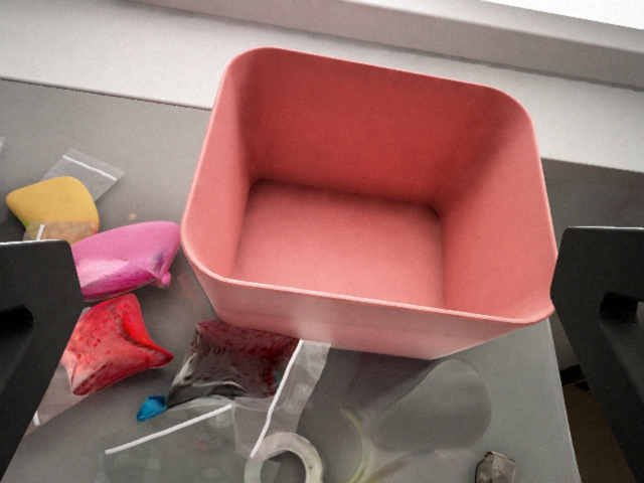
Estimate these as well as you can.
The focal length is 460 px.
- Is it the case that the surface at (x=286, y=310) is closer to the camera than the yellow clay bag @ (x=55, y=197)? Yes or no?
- Yes
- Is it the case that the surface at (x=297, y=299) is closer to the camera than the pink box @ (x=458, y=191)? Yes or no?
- Yes
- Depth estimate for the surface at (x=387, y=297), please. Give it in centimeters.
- Looks like 30.5cm.
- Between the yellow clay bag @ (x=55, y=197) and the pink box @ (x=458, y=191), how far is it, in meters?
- That's roughly 0.268m.
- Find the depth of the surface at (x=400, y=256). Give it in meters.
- It's about 0.322m away.
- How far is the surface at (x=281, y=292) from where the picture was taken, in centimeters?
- Roughly 18.3cm from the viewpoint.
